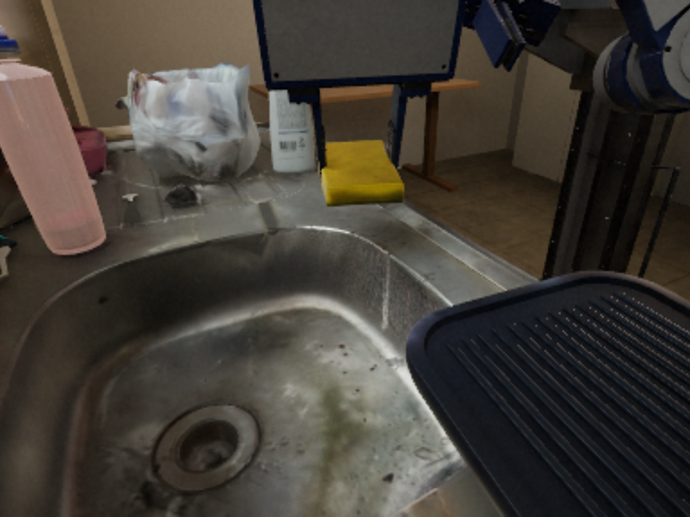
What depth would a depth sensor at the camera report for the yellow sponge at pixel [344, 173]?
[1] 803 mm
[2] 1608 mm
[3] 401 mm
[3] 401 mm
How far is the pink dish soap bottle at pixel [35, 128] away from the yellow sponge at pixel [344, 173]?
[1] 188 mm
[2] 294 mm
[2] 294 mm
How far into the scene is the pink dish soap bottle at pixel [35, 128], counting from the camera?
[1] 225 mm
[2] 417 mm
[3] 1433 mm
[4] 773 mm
[2] 417 mm
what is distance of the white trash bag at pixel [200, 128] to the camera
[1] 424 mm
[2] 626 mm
[2] 626 mm
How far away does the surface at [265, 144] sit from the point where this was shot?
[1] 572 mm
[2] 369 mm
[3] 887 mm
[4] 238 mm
[3] 887 mm
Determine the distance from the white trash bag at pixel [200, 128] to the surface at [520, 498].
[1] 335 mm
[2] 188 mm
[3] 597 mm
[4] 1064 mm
[3] 597 mm
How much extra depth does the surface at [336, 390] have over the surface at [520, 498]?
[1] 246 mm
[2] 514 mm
[1] 246 mm
